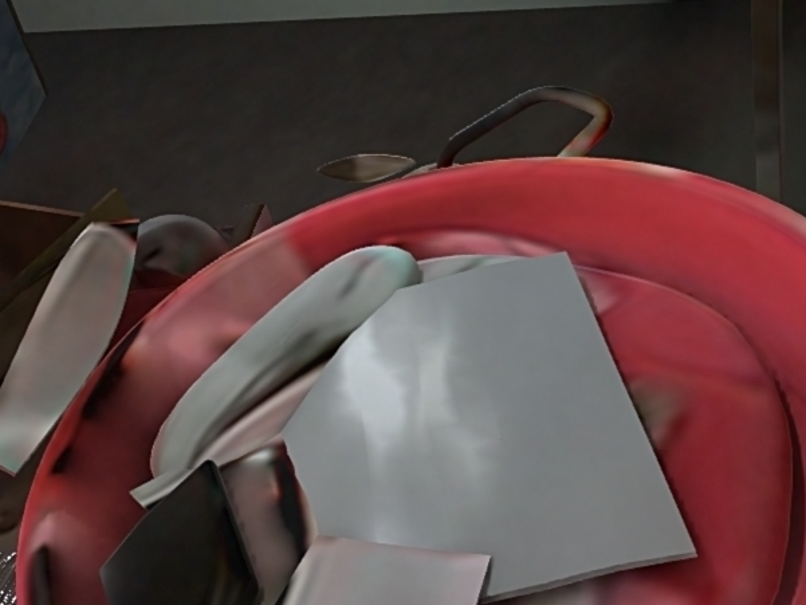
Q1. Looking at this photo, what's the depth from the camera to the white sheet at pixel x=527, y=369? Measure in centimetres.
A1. 43.0

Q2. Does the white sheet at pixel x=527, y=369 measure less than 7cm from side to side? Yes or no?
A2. No.

